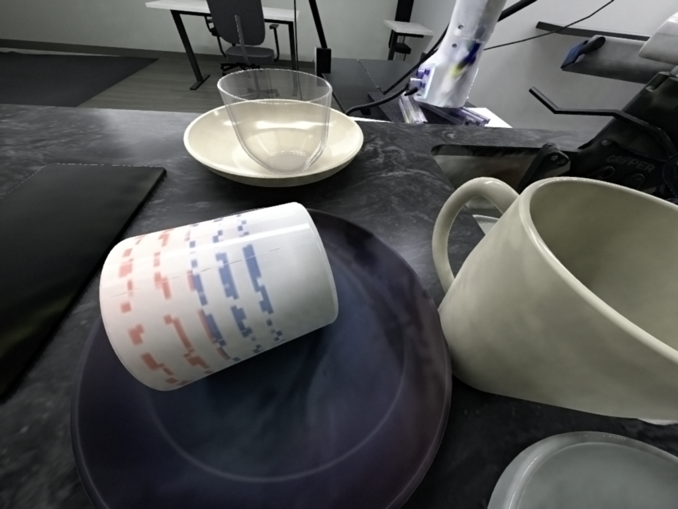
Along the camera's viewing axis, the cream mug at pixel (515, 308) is 79 millimeters out.
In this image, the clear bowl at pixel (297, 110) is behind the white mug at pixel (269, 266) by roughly 91 millimeters.
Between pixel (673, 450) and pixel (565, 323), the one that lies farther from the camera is pixel (673, 450).
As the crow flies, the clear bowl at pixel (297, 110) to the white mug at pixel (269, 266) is 162 millimeters.
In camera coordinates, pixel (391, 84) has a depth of 971 millimeters.
